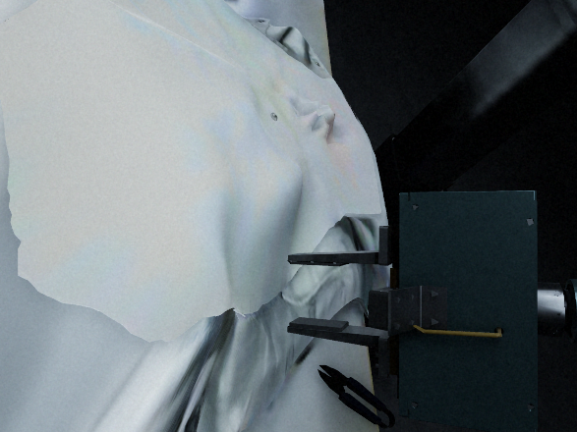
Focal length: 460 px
the white cloth @ <153, 114> camera depth (mm):
354
the thread snips @ <334, 382> camera depth (mm):
517
point <87, 380> camera depth (mm):
292
point <413, 182> camera depth (mm):
1004
